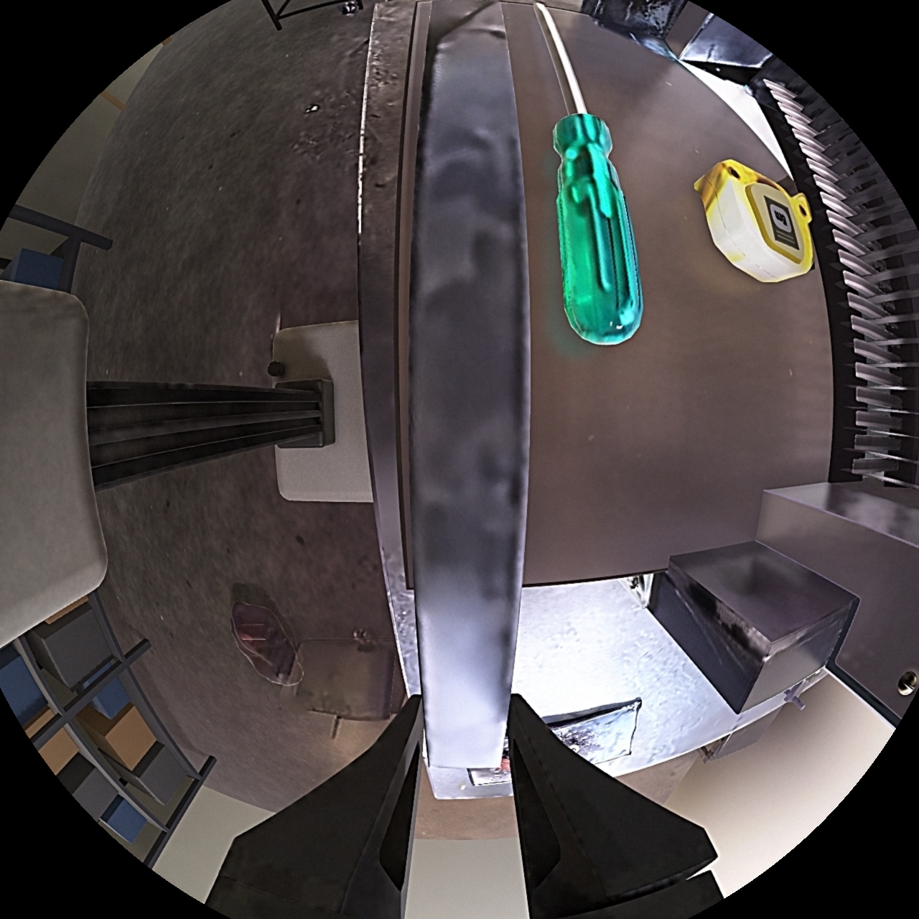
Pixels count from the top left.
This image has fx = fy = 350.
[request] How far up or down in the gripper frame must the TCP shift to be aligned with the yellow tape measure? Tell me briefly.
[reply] About 18 cm up.
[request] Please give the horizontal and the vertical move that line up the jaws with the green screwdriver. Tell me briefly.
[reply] The move is 4 cm right and 15 cm up.
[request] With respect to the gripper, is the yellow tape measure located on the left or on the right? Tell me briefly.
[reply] Looks like right.
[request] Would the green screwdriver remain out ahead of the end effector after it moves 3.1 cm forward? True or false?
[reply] false
